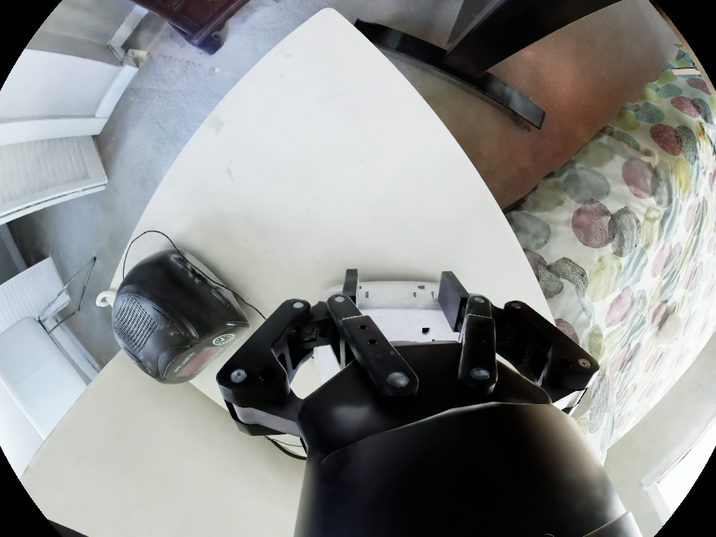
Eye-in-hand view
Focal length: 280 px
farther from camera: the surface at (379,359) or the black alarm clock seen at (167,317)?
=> The black alarm clock seen at (167,317), I'd say.
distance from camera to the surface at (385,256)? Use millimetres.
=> Roughly 198 mm.
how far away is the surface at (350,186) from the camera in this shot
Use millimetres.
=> Maybe 177 mm.
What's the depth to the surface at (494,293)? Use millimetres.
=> It's 209 mm away.
